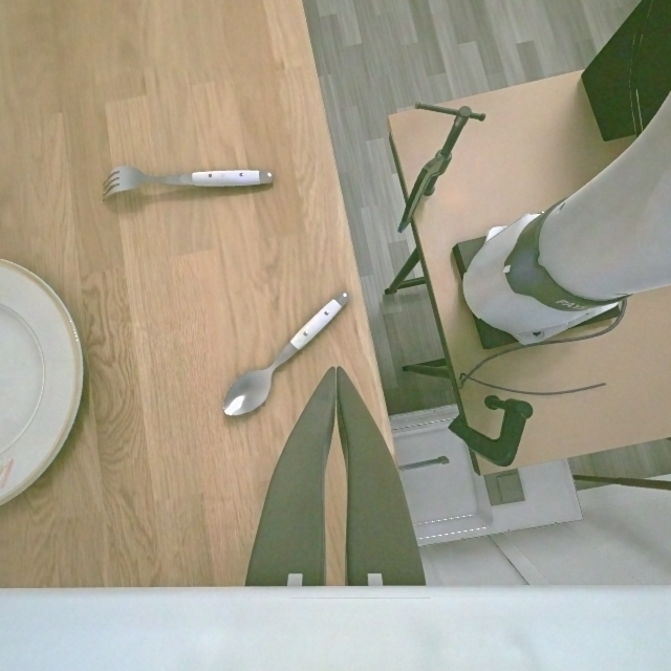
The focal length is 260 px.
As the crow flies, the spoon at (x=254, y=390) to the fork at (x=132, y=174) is 0.259 meters.
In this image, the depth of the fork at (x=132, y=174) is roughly 0.272 meters.
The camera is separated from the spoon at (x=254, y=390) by 0.269 meters.
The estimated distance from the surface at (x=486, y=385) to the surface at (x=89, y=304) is 0.519 meters.
